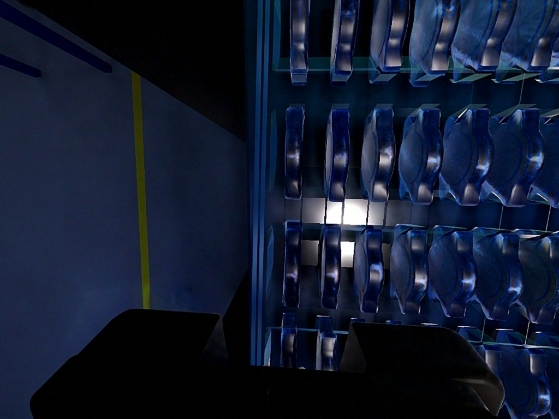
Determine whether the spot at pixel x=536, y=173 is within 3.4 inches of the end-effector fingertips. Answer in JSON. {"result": false}
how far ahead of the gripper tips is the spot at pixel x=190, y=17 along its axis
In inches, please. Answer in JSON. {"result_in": 5.1}
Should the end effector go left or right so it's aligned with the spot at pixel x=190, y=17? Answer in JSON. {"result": "left"}
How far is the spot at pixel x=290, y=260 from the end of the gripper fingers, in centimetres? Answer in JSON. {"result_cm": 6.6}
